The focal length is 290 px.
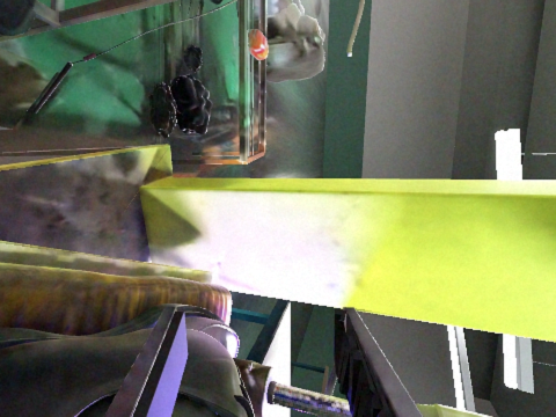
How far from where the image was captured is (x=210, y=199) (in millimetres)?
430

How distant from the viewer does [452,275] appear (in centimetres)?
37.0

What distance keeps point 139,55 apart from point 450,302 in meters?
1.524

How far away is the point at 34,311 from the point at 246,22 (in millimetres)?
1441

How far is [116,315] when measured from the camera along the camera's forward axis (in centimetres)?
21.3

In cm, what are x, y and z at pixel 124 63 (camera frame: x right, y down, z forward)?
(-68.8, -64.7, 121.2)

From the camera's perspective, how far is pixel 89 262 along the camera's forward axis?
220 millimetres

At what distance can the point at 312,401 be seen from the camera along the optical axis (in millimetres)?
238

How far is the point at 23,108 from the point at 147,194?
57.4cm

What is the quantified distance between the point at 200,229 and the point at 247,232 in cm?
8.1

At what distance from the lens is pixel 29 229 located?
298 mm

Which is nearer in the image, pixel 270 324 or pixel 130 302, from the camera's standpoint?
pixel 130 302

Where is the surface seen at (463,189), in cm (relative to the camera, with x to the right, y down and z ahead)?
(21.8, -2.2, 36.1)

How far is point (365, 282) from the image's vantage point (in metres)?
0.402

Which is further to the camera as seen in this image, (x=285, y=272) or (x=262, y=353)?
(x=262, y=353)

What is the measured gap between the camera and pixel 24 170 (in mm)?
290

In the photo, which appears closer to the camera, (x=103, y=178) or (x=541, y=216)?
(x=541, y=216)
